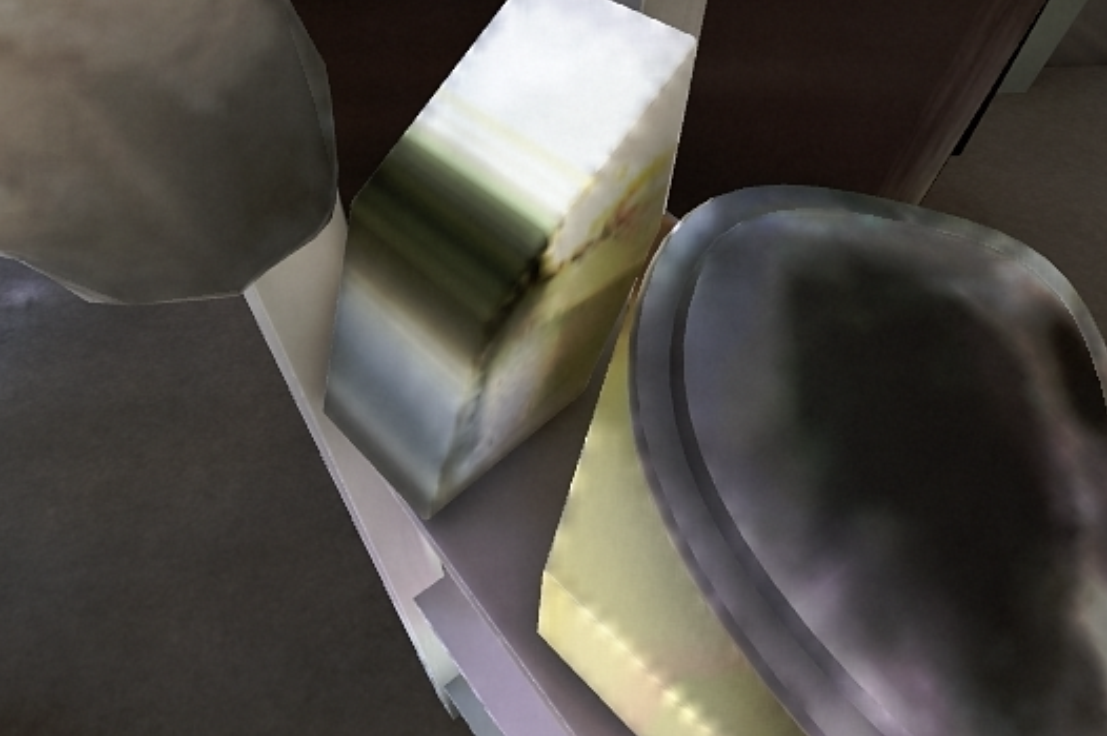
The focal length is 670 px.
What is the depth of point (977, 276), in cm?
13.3
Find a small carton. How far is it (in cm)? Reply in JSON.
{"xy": [457, 272], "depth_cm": 17.4}
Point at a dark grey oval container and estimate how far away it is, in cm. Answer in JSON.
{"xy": [918, 434], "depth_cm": 12.1}
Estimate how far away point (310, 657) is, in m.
0.73
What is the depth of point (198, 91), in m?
0.08
